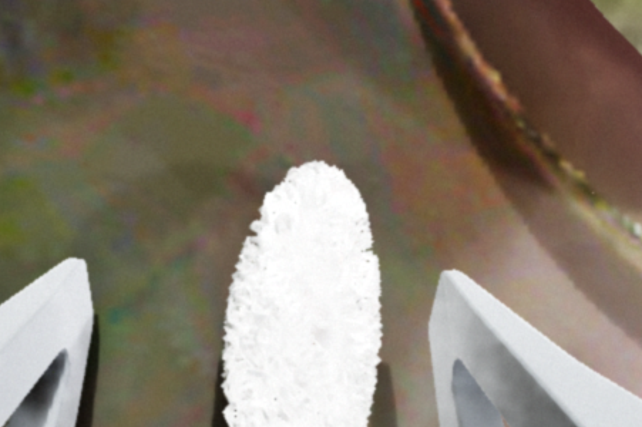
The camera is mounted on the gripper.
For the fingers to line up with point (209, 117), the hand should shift 1.2 centimetres to the left.
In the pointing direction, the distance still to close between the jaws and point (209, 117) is 4.4 centimetres.
